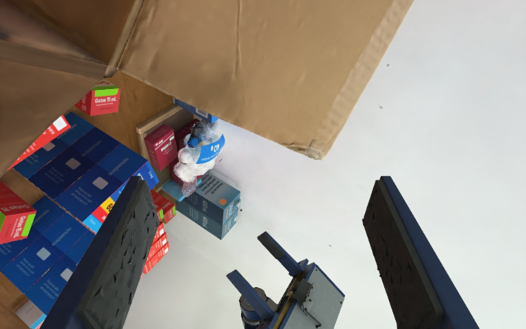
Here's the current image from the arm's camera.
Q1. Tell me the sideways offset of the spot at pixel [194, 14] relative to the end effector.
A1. Left 3.0 centimetres

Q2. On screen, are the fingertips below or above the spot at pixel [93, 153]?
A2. Below

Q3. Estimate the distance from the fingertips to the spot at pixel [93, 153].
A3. 35.0 centimetres

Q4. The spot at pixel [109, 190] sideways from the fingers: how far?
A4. Left 18.7 centimetres

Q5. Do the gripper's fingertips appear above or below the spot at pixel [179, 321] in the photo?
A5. Above

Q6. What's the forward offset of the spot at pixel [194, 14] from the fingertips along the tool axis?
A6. 5.8 centimetres

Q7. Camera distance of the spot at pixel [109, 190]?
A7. 36.1 centimetres

